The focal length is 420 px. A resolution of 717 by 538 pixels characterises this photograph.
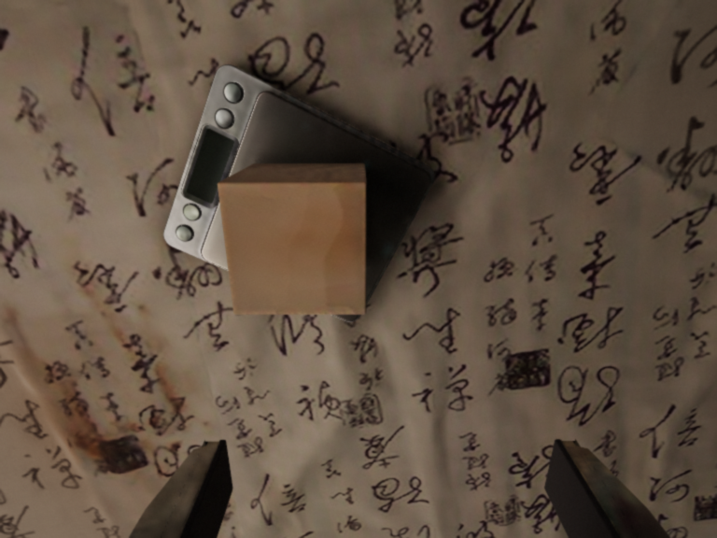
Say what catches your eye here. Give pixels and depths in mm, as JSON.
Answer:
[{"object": "light wooden block", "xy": [291, 226], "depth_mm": 171}]

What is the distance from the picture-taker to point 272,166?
20.8 cm

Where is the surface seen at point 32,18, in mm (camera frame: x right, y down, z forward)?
(-165, -127, 210)

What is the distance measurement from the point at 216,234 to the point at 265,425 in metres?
0.154

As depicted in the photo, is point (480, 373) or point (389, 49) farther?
point (480, 373)

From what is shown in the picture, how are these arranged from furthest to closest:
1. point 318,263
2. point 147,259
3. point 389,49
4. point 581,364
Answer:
point 581,364, point 147,259, point 389,49, point 318,263

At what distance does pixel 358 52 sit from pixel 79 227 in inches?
7.54

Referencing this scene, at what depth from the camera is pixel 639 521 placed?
98 mm

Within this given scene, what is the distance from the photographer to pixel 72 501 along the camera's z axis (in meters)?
0.332

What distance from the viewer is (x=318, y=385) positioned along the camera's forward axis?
29.2cm

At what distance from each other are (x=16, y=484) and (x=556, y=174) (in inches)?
17.72

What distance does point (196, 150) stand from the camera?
22.2 centimetres

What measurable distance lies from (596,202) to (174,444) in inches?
13.19

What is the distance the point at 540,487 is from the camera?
0.332 meters

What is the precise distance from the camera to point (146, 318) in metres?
0.274

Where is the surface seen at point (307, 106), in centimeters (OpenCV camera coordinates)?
(-2.6, -8.3, 21.4)

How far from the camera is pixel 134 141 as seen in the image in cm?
23.0

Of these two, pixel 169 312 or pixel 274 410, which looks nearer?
pixel 169 312
